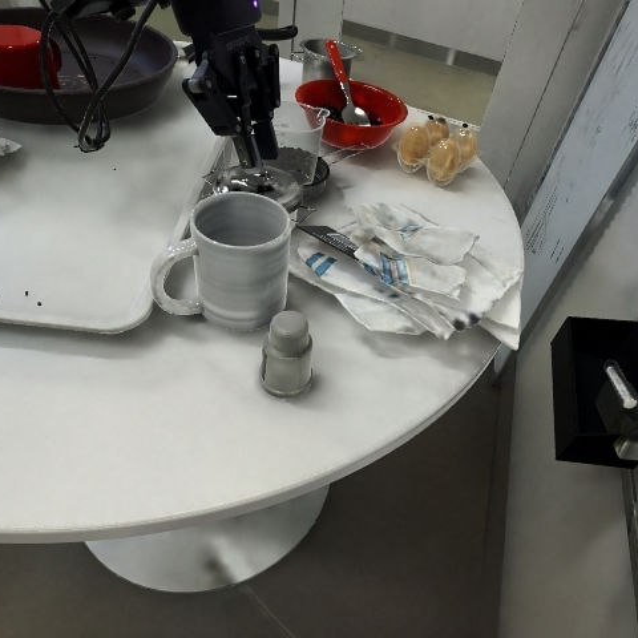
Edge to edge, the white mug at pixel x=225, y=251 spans 105 millimetres.
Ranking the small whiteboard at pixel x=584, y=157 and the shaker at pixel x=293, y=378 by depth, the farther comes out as the small whiteboard.
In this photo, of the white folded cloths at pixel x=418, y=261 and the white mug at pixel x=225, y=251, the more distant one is the white folded cloths.
